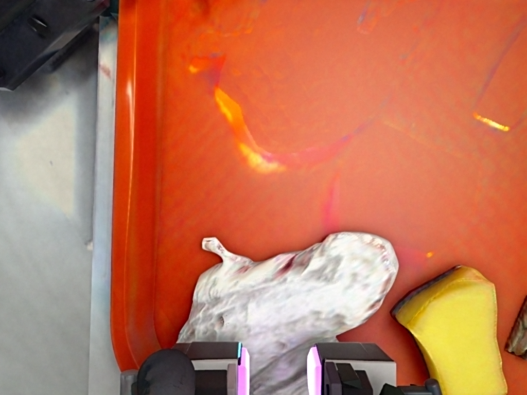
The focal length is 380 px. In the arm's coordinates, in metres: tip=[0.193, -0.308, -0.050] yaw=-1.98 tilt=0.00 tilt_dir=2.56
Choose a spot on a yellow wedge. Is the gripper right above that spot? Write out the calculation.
Yellow wedge: at (446, 328)
Spot straight below the gripper: (276, 349)
Offset right in the picture ≈ 0.081 m
Offset up in the picture ≈ 0.012 m
Picture right, in the arm's axes = (cos(yaw), sin(yaw)) = (cos(-1.98), sin(-1.98)) = (-0.398, -0.917)
Picture up, in the arm's axes = (-sin(yaw), cos(yaw)) = (0.917, -0.398)
Move = offset right × picture right + offset up × picture up = 0.081 × (-0.398, -0.917) + 0.012 × (0.917, -0.398) = (-0.021, -0.079) m
Goal = tip + move = (0.193, -0.308) + (-0.021, -0.079) = (0.172, -0.387) m
Length of the move = √((-0.021)² + (-0.079)²) = 0.082 m
Lined up (within 0.02 m)? 0.082 ≥ 0.02, so no
